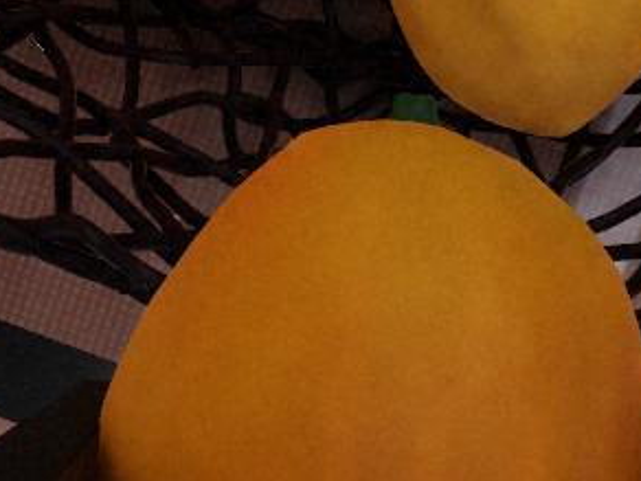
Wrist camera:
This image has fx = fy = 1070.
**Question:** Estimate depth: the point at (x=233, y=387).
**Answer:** Around 7.7cm.

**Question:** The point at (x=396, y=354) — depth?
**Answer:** I'd say 7.5cm.

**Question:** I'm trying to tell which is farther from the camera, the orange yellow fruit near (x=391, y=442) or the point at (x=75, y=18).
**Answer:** Farther: the point at (x=75, y=18)

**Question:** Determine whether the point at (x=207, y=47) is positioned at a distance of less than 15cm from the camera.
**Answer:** no

